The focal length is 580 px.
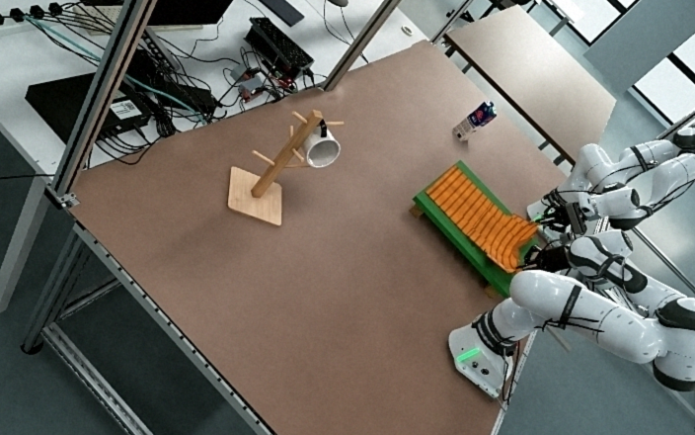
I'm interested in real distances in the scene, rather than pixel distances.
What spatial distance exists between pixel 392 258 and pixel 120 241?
0.852m

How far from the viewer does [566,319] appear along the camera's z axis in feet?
4.705

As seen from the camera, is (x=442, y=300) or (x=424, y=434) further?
(x=442, y=300)

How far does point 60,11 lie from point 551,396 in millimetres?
2914

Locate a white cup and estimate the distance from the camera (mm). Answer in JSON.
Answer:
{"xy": [319, 146], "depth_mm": 1578}

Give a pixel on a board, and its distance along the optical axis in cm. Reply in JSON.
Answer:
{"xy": [489, 267], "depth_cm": 199.5}

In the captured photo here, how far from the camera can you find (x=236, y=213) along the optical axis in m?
1.569

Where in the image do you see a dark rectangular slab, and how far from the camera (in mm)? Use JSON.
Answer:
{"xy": [293, 18], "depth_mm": 2427}

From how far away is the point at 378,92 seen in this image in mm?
2477

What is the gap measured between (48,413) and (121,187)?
794 mm

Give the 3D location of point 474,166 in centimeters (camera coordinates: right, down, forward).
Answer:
(56.3, -22.6, 257.6)

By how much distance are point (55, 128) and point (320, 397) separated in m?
0.903

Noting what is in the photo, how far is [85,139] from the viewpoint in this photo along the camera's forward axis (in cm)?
116.4

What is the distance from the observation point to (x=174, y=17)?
165.5 cm

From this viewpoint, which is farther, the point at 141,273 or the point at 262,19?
the point at 262,19

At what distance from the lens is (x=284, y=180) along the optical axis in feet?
5.802

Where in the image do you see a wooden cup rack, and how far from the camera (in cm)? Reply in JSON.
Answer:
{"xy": [262, 196], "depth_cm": 165.2}

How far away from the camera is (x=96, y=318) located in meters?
1.957

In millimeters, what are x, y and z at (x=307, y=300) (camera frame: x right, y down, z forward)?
(-106, 218, 1529)

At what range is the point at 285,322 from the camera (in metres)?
1.442

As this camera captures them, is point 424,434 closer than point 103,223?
No
